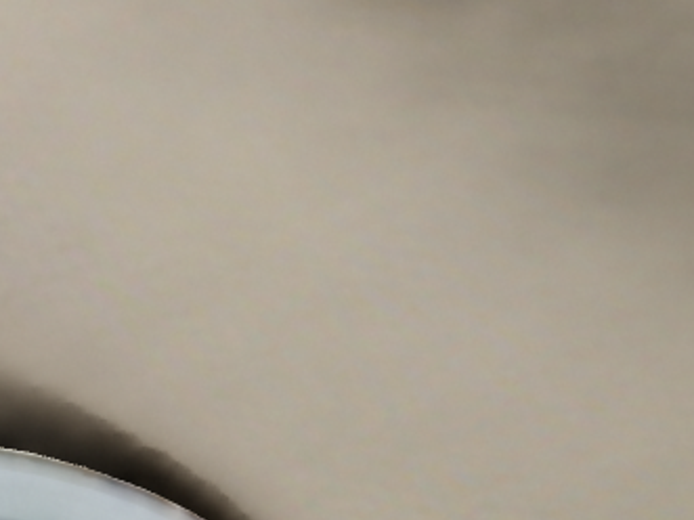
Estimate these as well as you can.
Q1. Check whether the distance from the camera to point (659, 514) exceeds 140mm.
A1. yes

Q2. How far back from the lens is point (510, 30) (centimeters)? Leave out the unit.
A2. 17.4

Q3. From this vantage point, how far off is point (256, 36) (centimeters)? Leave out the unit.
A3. 17.6

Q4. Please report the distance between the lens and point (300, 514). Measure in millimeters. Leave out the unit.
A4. 214

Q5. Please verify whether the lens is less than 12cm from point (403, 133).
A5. no

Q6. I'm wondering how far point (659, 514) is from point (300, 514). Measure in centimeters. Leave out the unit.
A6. 3.9

